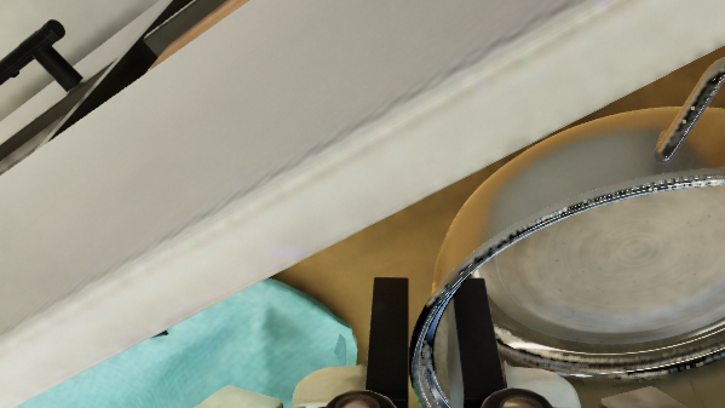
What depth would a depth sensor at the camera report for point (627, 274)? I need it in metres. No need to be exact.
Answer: 0.18 metres
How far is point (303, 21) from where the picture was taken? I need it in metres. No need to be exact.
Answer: 0.18 metres
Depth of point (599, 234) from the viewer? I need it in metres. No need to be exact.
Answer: 0.17 metres
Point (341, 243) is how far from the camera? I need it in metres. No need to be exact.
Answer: 0.21 metres
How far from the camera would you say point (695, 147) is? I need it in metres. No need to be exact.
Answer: 0.13 metres
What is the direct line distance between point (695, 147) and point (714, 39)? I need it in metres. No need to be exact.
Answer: 0.04 metres
